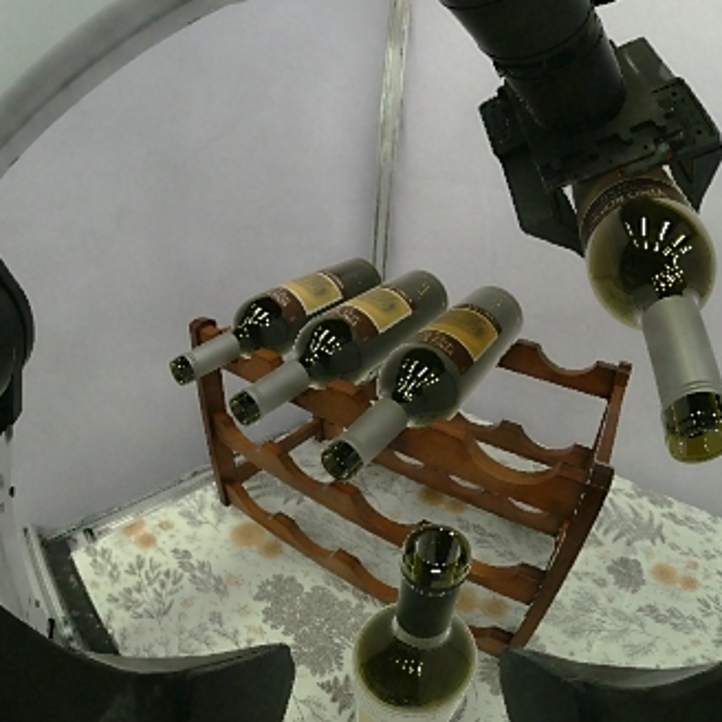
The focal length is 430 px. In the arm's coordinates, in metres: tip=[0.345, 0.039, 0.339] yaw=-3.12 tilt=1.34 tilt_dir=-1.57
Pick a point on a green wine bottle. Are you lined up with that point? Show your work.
Green wine bottle: at (412, 665)
Where the gripper would land if lowered straight down: below the picture
Gap right in the picture ~ 0.014 m
Gap up in the picture ~ 0.042 m
Picture right, in the arm's axes = (cos(yaw), sin(yaw)) = (cos(-3.12), sin(-3.12)) = (-1.000, -0.022)
Picture up, in the arm's axes = (-sin(yaw), cos(yaw)) = (0.022, -1.000)
Move = gap right * picture right + gap up * picture up = 0.014 * (-1.000, -0.022) + 0.042 * (0.022, -1.000) = (-0.013, -0.042) m
Target = tip + move = (0.345, 0.039) + (-0.013, -0.042) = (0.332, -0.003) m
Distance to move = sqrt((-0.013)**2 + (-0.042)**2) = 0.044 m
Lined up (within 0.02 m)? 0.044 >= 0.02, so no
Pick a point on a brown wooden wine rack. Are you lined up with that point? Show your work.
Brown wooden wine rack: at (586, 474)
Where the gripper would land if lowered straight down: below the picture
Gap right in the picture ~ 0.126 m
Gap up in the picture ~ 0.147 m
Picture right, in the arm's axes = (cos(yaw), sin(yaw)) = (cos(-3.12), sin(-3.12)) = (-1.000, -0.022)
Picture up, in the arm's axes = (-sin(yaw), cos(yaw)) = (0.022, -1.000)
Move = gap right * picture right + gap up * picture up = 0.126 * (-1.000, -0.022) + 0.147 * (0.022, -1.000) = (-0.123, -0.150) m
Target = tip + move = (0.345, 0.039) + (-0.123, -0.150) = (0.222, -0.111) m
Distance to move = sqrt((-0.123)**2 + (-0.150)**2) = 0.194 m
Lined up (within 0.02 m)? 0.194 >= 0.02, so no
